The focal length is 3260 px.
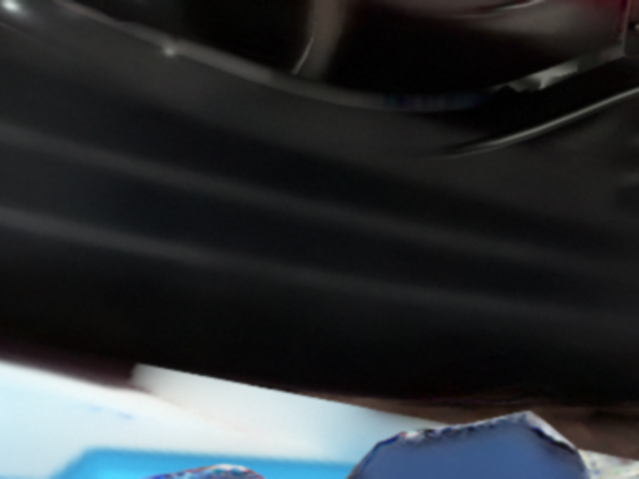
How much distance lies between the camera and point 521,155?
0.571 metres

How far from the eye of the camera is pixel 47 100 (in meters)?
0.573

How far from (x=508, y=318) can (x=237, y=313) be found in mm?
48

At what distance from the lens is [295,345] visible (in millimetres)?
581

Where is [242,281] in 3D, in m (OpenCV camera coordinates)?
(-0.014, 0.008, 0.580)

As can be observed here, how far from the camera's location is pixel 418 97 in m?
0.580

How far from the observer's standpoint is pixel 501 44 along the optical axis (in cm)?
59.7

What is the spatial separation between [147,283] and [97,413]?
0.084ft

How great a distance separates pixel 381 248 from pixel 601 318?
0.134 ft

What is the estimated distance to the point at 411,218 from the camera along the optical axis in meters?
0.575

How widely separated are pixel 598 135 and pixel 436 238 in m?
0.034

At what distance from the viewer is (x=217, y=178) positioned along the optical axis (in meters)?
0.575

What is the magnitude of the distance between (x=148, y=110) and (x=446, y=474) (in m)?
0.098

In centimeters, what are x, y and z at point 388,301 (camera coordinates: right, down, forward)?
(1.2, 1.1, 57.8)

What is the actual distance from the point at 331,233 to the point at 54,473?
0.065 metres

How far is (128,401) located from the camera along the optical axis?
576 mm

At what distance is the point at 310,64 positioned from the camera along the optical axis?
597 millimetres

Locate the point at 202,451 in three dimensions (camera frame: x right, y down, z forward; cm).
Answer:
(-2.0, 3.7, 56.7)
